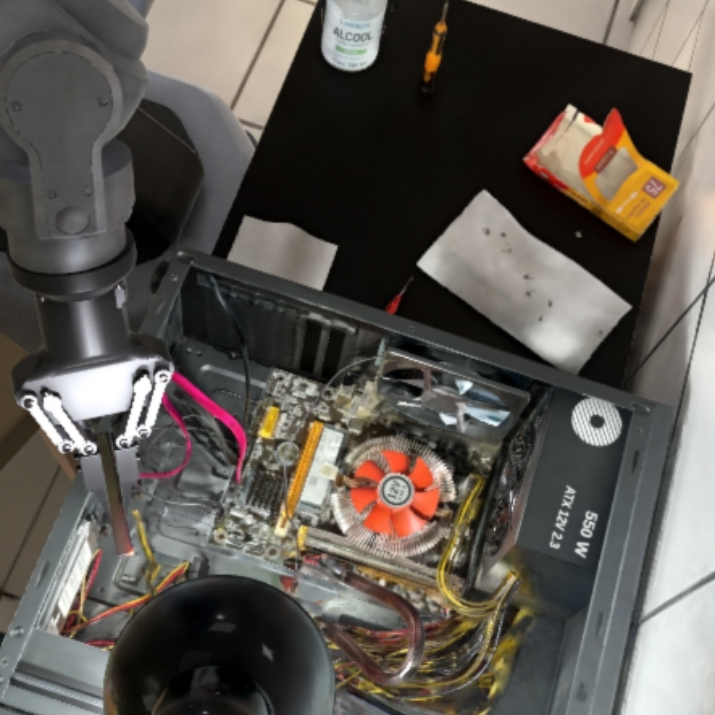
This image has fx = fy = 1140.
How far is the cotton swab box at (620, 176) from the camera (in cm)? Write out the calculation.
Physical size ≈ 14.8 cm
Endpoints: (551, 122), (661, 208)
Apparent size = √((661 - 551)² + (208 - 122)²) = 140 px
Distance from the camera = focal length · physical size / apparent size = 1140 · 14.8 / 140 = 120.5 cm
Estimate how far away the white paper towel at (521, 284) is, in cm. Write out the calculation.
Physical size ≈ 19.1 cm
Endpoints: (448, 226), (598, 345)
Apparent size = √((598 - 448)² + (345 - 226)²) = 191 px
Distance from the camera = focal length · physical size / apparent size = 1140 · 19.1 / 191 = 114.0 cm
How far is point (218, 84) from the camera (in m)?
2.11
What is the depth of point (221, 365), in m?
1.04
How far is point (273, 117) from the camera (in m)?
1.17
